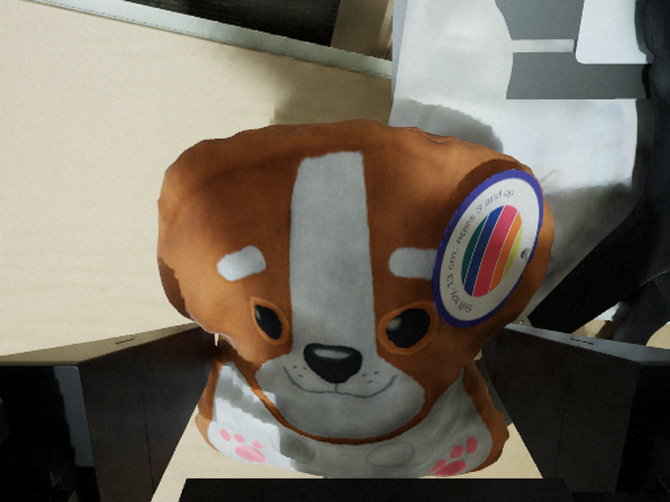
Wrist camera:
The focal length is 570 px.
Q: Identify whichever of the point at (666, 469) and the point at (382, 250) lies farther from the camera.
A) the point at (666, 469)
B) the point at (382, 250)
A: B)
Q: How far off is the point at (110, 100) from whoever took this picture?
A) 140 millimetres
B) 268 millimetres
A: B)
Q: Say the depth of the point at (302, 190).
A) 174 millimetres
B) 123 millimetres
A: B)
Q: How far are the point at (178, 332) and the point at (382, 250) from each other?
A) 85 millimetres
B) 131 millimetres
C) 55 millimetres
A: C)
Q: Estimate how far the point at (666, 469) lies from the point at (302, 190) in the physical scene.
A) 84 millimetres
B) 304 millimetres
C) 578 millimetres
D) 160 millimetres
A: A)
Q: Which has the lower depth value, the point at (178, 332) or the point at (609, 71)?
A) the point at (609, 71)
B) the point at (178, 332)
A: B)
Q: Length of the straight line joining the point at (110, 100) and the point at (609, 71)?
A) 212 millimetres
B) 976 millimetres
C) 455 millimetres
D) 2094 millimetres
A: A)
